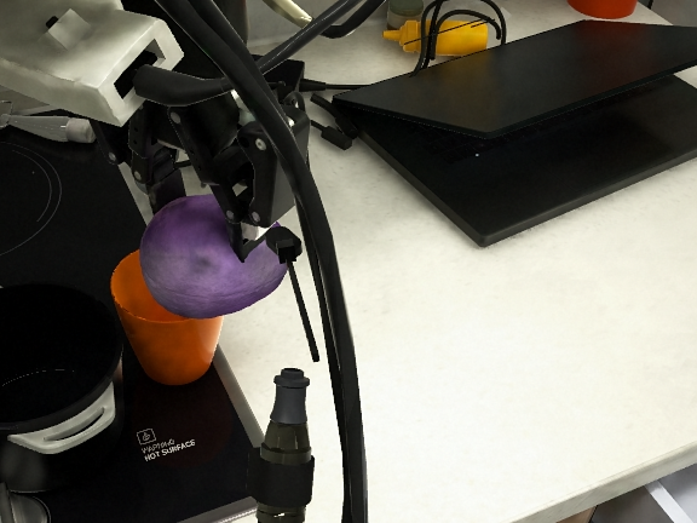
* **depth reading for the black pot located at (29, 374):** 61.3 cm
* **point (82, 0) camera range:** 32.3 cm
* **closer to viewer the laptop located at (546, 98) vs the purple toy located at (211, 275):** the purple toy
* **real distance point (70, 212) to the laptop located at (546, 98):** 41.4 cm
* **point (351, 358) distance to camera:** 23.6 cm
